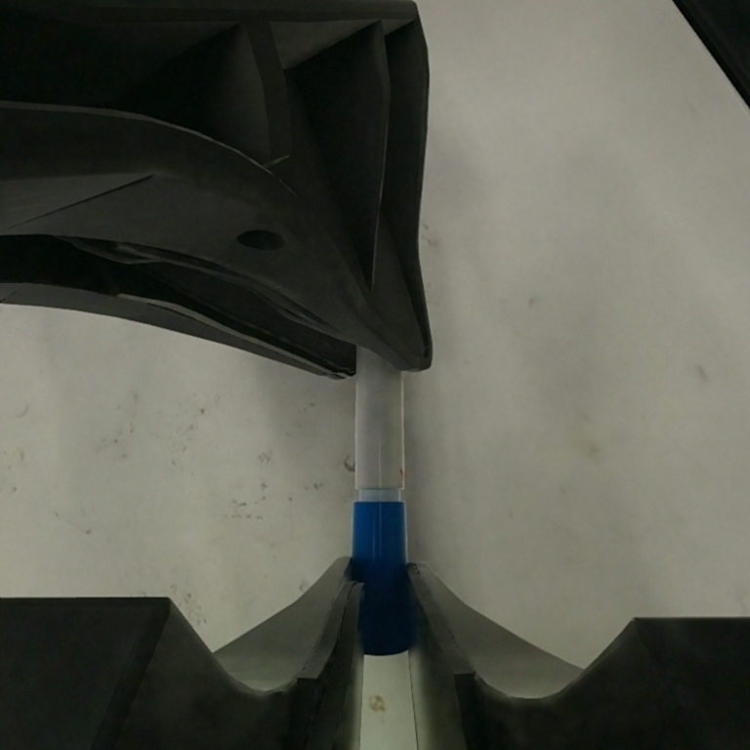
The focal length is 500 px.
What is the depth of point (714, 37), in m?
0.183
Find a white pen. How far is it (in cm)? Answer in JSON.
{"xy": [383, 483], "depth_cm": 12.7}
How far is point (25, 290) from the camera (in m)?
0.077
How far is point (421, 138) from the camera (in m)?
0.108
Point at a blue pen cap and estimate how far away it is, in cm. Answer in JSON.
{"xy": [384, 521], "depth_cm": 12.4}
